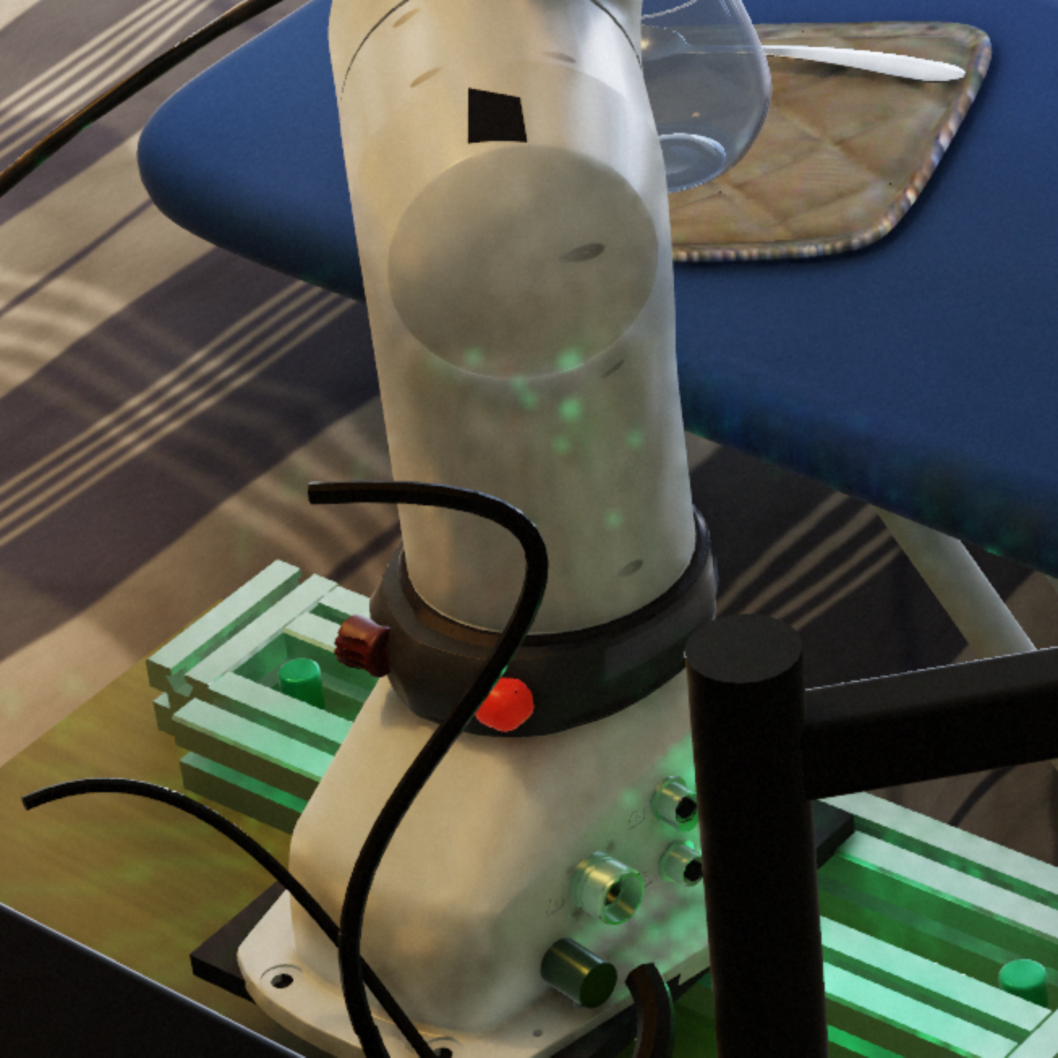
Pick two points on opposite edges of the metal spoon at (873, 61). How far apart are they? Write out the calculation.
True span: about 9.3 cm
Edge pixels: (769, 45), (963, 76)
Apparent span = sqrt((963 - 769)^2 + (76 - 45)^2) = 196 px
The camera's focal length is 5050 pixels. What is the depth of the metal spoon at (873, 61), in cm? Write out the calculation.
Depth = focal length * true span / apparent span = 5050 * 9.3 / 196 = 239.6 cm
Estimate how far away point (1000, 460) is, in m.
2.06
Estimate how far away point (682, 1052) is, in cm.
193.9
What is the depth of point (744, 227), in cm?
223.2
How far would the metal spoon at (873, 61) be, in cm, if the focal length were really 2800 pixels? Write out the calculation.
Depth = focal length * true span / apparent span = 2800 * 9.3 / 196 = 132.9 cm
